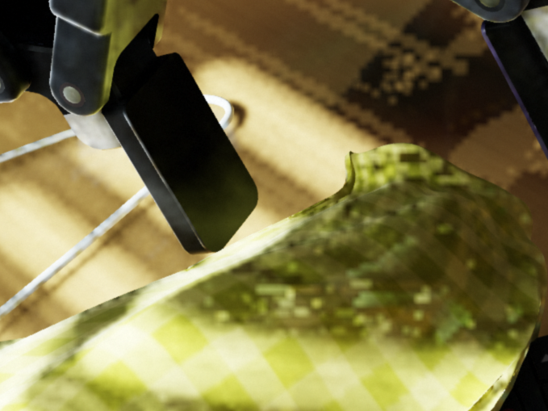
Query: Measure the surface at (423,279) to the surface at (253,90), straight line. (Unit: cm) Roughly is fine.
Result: The distance is about 17 centimetres.
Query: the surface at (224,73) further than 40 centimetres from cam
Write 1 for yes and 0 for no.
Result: 1
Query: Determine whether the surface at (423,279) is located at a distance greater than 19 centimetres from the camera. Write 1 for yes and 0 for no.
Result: 1
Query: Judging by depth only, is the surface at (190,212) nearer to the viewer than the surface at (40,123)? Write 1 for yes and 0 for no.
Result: 1
